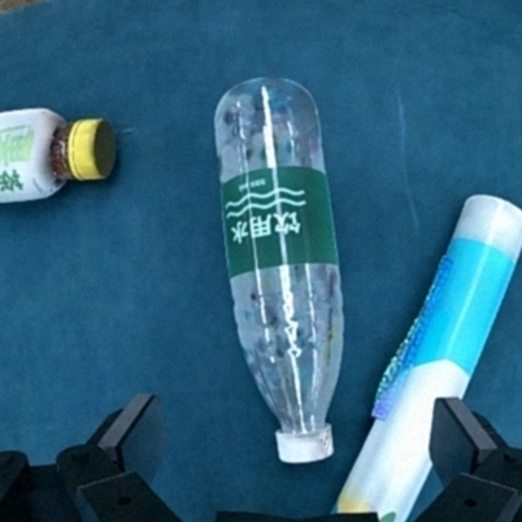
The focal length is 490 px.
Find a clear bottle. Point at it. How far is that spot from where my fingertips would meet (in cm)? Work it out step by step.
Where the fingertips would meet: at (297, 417), depth ~ 15.5 cm
Clear bottle: at (304, 362), depth ~ 25.6 cm
Forward = object depth - fingertip depth = 25.6 - 15.5 = 10.1 cm
Right of the fingertips ~ 0.1 cm
Down from the fingertips ~ -1.1 cm
Straight-line distance = sqrt(forward**2 + right**2 + down**2) = sqrt(10.1**2 + 0.1**2 + (-1.1)**2) = 10.2 cm
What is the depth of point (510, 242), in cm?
27.9
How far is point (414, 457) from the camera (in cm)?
27.1
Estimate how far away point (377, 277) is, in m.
0.32
